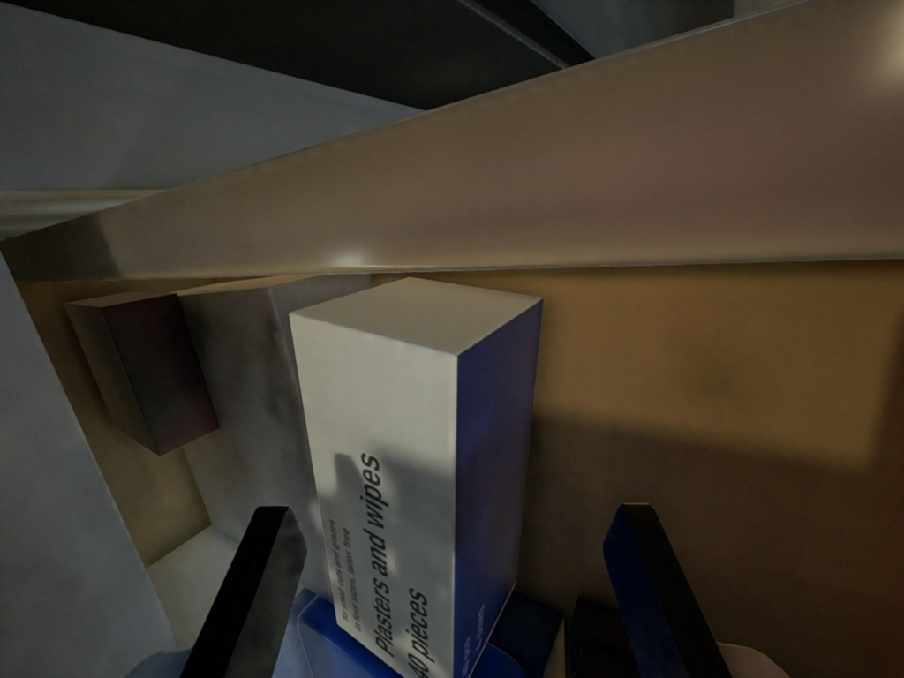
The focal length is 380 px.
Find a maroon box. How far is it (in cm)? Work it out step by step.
Position in the image: (139, 384)
Opposite edges: (118, 294), (181, 446)
Size in the image = sqrt((181 - 118)^2 + (446 - 294)^2) = 165 px
Real size ≈ 7.0 cm
Distance from the camera = focal length * real size / size in the image = 380 * 7.0 / 165 = 16.1 cm
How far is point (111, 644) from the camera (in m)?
0.103
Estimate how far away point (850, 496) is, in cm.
9.8
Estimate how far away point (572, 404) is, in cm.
13.1
